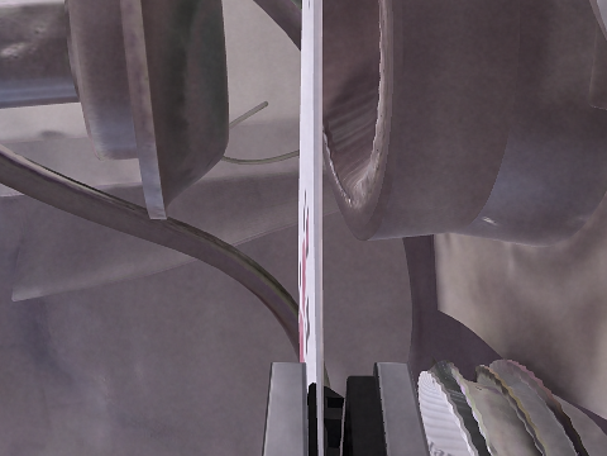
is the spot at pixel column 522, row 340 more distant from the lens than the white paper disc @ column 316, row 80
Write 1 for yes and 0 for no.
1
distance from camera to the spot at pixel column 138, row 42? Use cm.
about 28.6 centimetres
Is the spot at pixel column 484, row 427 further away from the camera than the spot at pixel column 462, row 67? Write 1 for yes and 0 for no.
1
Taking 90 centimetres as the threshold, is the spot at pixel column 559, row 217 beyond it from the camera? Write 1 for yes and 0 for no.
0
Tell me if the spot at pixel column 70, row 66 is farther away than the spot at pixel column 406, row 388. Write 1 for yes and 0 for no.
1
